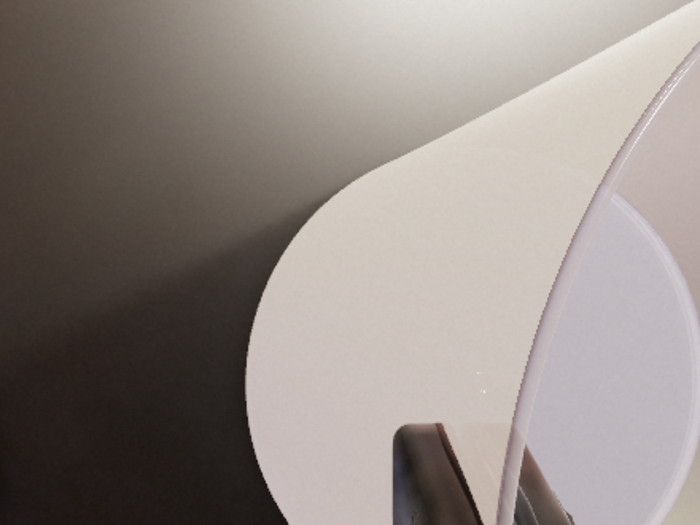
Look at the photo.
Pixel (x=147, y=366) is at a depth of 46.5 cm.
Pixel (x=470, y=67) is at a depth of 48.5 cm.
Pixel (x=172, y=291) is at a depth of 46.6 cm.
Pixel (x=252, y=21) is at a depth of 46.6 cm.
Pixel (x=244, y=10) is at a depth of 46.6 cm.
